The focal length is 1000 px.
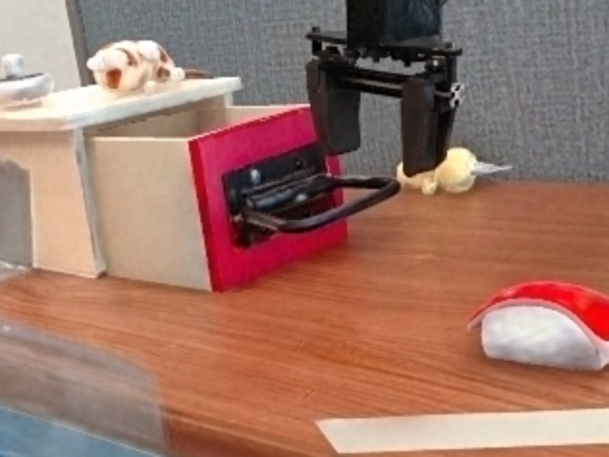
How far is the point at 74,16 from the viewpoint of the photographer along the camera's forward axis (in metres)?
1.019

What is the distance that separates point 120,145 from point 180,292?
0.305 ft

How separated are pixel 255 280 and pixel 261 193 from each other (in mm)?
51

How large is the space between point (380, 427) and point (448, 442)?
0.099 feet

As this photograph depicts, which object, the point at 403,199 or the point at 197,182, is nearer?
the point at 197,182

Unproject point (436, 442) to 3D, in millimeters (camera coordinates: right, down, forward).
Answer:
(48, 77, 359)

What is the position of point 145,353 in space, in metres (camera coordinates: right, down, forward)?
(-0.077, 0.061, 0.491)

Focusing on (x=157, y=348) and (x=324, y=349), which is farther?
(x=157, y=348)

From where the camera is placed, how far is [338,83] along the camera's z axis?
1.751 feet

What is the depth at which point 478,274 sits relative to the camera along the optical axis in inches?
21.15

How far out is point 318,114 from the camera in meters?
0.539

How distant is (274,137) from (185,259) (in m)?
0.088

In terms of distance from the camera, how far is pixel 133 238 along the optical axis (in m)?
0.608

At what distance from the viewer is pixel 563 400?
37.7 centimetres

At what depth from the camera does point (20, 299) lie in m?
0.611

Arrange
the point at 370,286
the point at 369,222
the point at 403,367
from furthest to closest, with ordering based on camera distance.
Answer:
the point at 369,222, the point at 370,286, the point at 403,367

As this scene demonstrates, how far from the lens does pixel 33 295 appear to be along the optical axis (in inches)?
24.21
